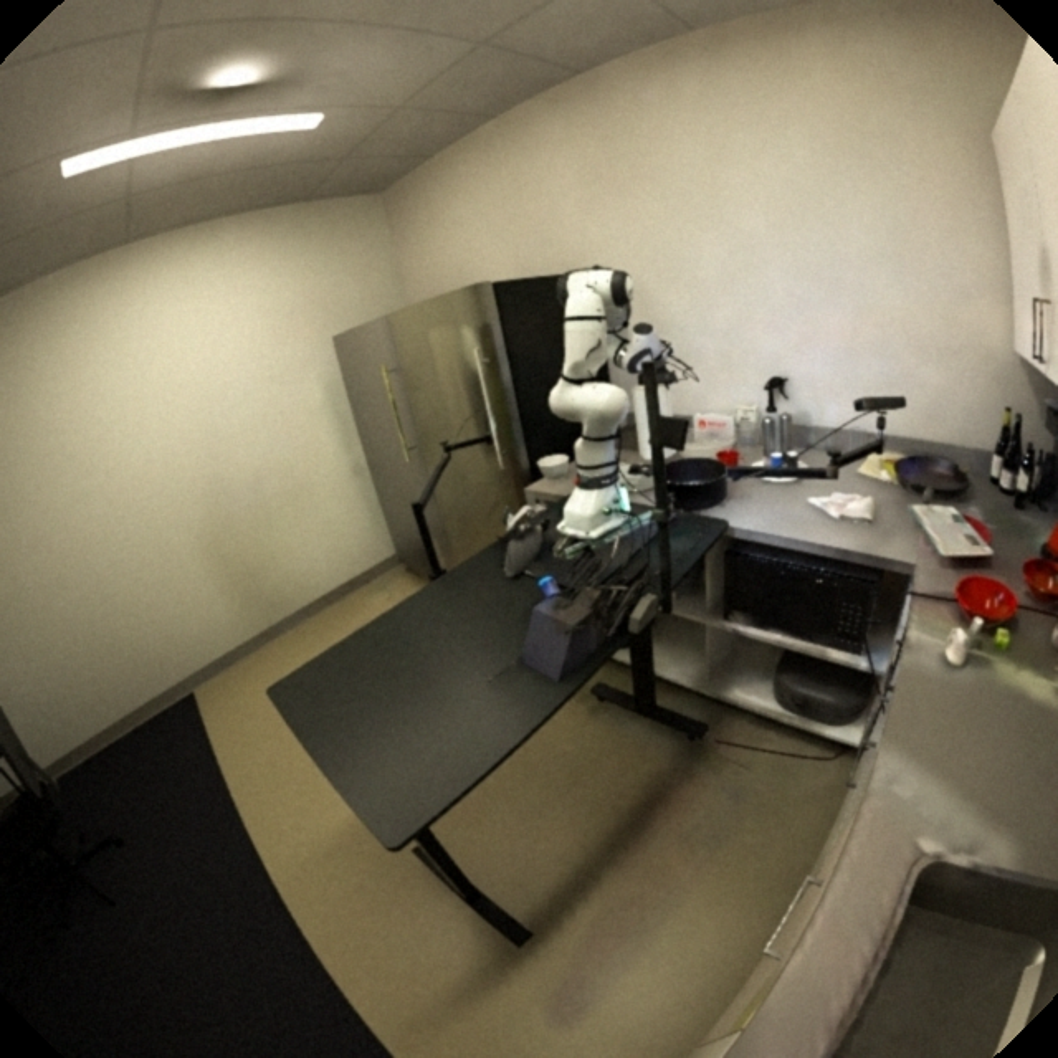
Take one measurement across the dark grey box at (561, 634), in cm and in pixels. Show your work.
Real size: about 15.5 cm
Opposite edges: (545, 675), (574, 603)
Apparent size = sqrt((574 - 545)^2 + (675 - 603)^2) = 78 px
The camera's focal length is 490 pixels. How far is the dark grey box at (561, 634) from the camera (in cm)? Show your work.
Depth = focal length * real size / apparent size = 490 * 15.5 / 78 = 97.4 cm
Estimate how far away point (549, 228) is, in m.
2.18
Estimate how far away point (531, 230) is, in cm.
225.5
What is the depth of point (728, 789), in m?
1.49
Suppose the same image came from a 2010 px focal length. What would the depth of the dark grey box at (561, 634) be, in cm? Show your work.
Depth = focal length * real size / apparent size = 2010 * 15.5 / 78 = 399.4 cm
